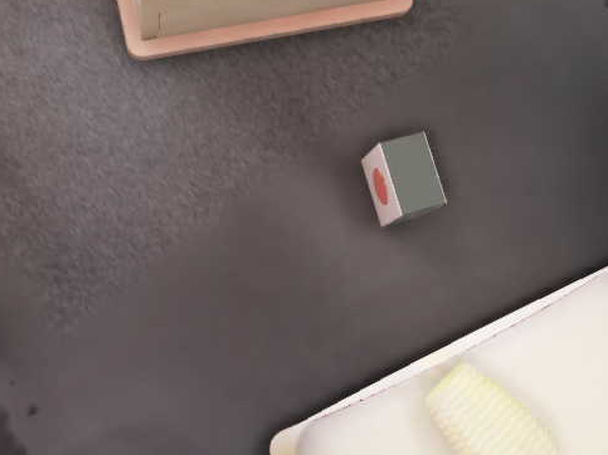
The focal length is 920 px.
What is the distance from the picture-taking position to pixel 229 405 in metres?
0.432

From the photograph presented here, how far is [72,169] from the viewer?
1.429 ft

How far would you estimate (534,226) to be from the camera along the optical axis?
1.541 feet

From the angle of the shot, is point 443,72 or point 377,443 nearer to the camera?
point 377,443

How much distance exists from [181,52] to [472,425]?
223 mm

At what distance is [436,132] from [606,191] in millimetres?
94

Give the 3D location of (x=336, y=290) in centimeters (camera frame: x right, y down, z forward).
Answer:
(1.6, 3.1, 44.8)

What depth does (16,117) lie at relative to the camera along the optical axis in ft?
1.426

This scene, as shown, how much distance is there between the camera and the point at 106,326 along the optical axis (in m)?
0.428

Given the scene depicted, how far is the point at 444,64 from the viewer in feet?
1.557

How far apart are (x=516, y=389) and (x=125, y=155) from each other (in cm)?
22.0

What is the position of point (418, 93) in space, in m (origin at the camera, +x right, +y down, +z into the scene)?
(0.058, -0.068, 0.470)

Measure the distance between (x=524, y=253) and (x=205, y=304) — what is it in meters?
0.162

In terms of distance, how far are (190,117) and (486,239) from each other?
0.522ft

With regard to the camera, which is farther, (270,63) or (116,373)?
(270,63)

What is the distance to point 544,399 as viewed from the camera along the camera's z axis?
0.453m

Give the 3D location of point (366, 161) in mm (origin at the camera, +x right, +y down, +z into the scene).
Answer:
(31, -32, 449)

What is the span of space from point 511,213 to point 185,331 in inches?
6.84

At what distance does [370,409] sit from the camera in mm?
437

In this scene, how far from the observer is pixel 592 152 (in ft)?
1.577

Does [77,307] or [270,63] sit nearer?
[77,307]
